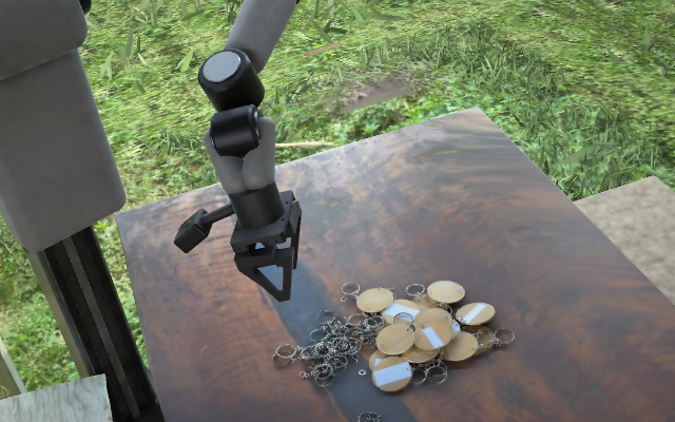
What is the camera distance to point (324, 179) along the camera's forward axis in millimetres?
1434

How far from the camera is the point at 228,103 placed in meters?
1.002

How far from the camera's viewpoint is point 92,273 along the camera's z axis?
4.929 ft

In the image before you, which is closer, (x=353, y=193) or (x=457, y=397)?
(x=457, y=397)

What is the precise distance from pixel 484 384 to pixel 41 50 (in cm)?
69.5

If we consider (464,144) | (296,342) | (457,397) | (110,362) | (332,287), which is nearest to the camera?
(457,397)

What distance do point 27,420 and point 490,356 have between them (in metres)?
0.837

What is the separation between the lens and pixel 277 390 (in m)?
1.090

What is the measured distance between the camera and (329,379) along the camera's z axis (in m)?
1.095

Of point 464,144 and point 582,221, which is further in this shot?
point 464,144

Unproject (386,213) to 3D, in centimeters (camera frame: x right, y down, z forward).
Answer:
(7.6, 0.4, 134.5)

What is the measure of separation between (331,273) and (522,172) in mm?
366

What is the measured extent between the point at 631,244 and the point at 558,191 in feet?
1.291

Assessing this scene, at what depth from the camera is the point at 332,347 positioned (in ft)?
3.678

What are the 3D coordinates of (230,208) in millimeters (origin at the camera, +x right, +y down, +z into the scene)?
(-126, -3, 1021)

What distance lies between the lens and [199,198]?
1.433 meters

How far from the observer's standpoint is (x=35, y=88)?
3.785 feet
